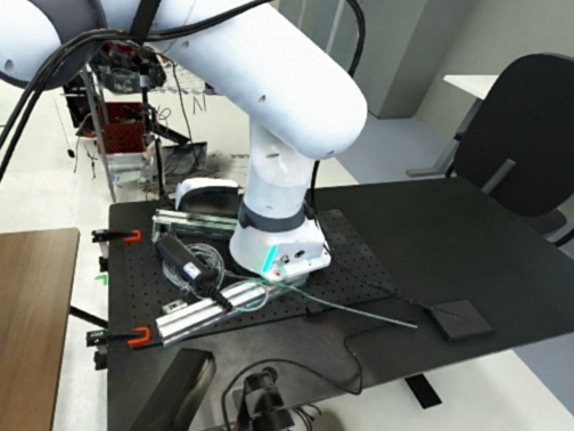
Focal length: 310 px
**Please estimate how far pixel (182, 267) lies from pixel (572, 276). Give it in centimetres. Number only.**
100.8

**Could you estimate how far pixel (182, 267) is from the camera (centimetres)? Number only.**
59.6

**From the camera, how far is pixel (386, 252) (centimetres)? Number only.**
87.1

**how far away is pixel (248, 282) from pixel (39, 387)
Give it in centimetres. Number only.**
43.8

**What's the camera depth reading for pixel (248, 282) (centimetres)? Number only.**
61.0

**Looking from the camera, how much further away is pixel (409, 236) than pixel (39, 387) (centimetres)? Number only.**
48.2

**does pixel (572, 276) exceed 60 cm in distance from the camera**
Yes

